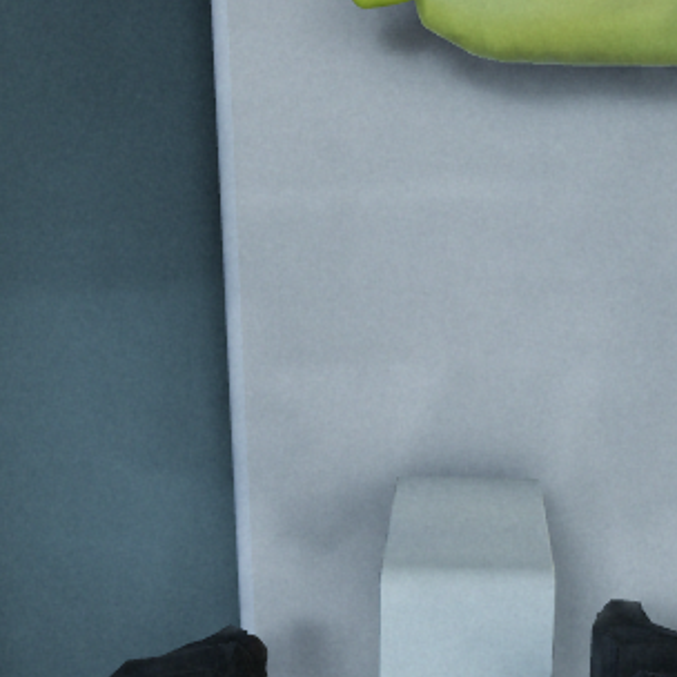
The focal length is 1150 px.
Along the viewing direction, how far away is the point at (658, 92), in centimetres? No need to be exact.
16 centimetres
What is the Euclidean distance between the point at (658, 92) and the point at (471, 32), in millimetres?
32 millimetres
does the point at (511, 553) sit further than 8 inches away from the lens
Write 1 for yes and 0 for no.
0
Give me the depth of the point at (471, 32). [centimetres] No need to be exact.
14 centimetres
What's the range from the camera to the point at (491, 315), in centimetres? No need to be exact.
17 centimetres
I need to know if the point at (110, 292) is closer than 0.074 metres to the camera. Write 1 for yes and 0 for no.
0
